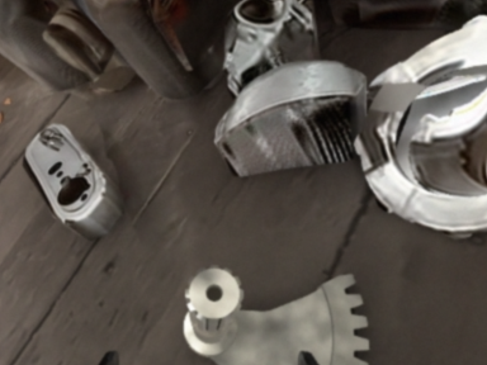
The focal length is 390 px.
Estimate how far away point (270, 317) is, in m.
0.200
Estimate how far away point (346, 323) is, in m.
0.187
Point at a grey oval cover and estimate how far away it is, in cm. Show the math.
Position in the image: (80, 174)
Edge pixels: (45, 204), (98, 163)
Apparent size = sqrt((98 - 45)^2 + (204 - 163)^2) = 67 px
Physical size: about 5.2 cm
Distance from the camera = focal length * physical size / apparent size = 390 * 5.2 / 67 = 30.3 cm
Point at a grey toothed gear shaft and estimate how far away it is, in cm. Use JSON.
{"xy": [231, 337], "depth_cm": 19.4}
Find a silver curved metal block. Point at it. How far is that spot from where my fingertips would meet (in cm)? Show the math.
Where the fingertips would meet: at (208, 353), depth: about 11.0 cm
Silver curved metal block: at (312, 118), depth: about 21.9 cm
Forward = object depth - fingertip depth = 21.9 - 11.0 = 10.9 cm
Right of the fingertips: about 6.0 cm
Down from the fingertips: about -9.7 cm
Distance = sqrt(forward^2 + right^2 + down^2) = sqrt(10.9^2 + 6.0^2 + (-9.7)^2) = 15.8 cm
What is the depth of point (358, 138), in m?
0.221
